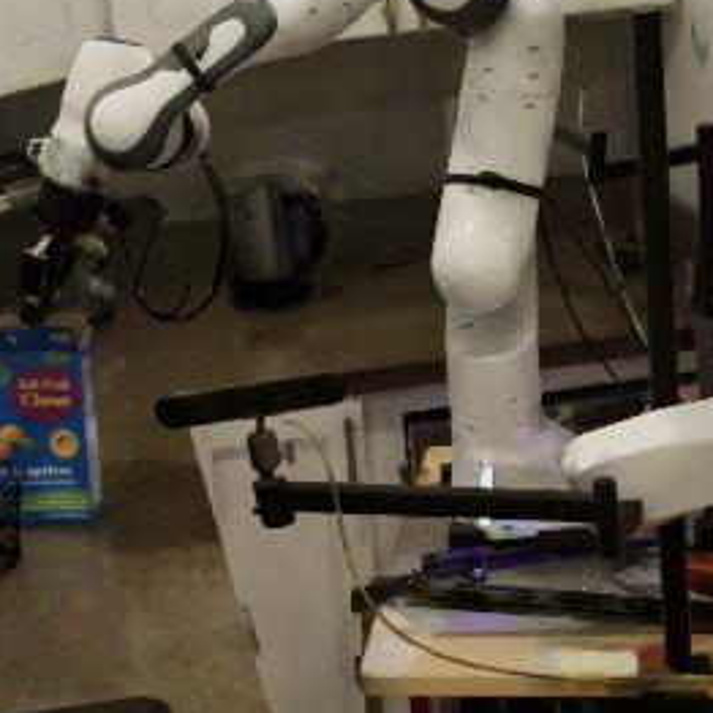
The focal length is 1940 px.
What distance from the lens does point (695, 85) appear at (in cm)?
318.4

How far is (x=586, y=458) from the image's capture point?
6.072 ft

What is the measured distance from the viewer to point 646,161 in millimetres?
1872

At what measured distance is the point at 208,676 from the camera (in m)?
1.993

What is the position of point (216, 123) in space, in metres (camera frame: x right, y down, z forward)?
(-0.245, -0.407, 3.417)

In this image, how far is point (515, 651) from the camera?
83.37 inches

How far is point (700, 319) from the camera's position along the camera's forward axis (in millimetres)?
2578

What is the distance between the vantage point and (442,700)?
3.126m

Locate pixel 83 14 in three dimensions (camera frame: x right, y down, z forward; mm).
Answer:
(-415, -518, 2968)

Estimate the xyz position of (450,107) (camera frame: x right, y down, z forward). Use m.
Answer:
(0.168, -0.444, 3.476)

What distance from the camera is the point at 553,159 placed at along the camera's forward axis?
3.543 metres

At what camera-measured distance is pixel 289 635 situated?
303.6cm
